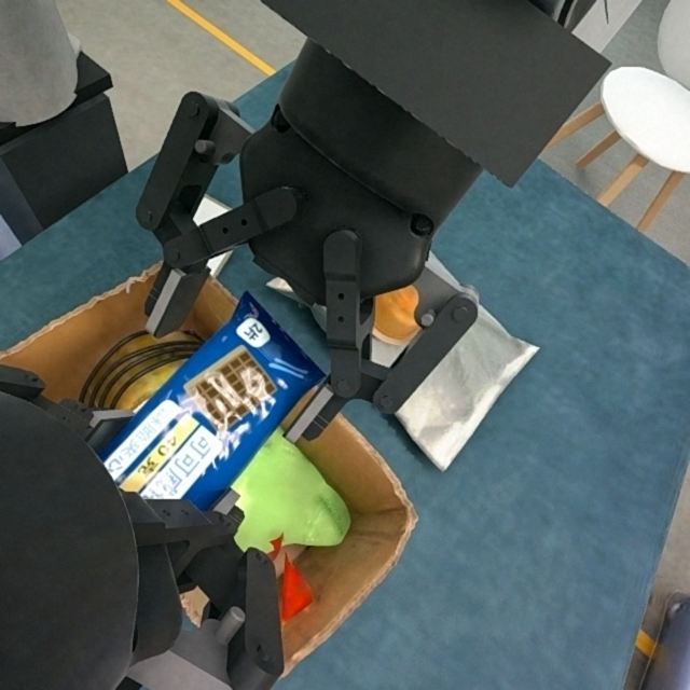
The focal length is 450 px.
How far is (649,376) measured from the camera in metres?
0.57

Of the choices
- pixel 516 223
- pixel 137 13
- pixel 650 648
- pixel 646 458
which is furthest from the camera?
pixel 137 13

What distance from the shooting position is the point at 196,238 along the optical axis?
0.19 meters

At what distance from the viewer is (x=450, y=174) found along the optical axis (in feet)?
0.47

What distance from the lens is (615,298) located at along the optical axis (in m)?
0.61

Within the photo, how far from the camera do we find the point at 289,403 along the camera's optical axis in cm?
21.6

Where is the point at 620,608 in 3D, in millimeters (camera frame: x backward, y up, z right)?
(-451, -262, 273)

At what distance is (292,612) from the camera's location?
28.9 cm

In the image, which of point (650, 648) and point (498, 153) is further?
point (650, 648)

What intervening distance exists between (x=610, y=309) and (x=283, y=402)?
550 millimetres

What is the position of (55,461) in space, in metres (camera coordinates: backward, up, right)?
(-0.073, -0.019, -0.047)

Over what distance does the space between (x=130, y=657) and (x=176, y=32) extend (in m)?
2.03

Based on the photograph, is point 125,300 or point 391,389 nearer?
point 391,389

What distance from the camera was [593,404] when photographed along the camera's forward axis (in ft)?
1.76

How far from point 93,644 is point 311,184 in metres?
0.15

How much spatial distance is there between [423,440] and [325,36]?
1.289 feet

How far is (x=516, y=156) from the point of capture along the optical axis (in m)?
0.09
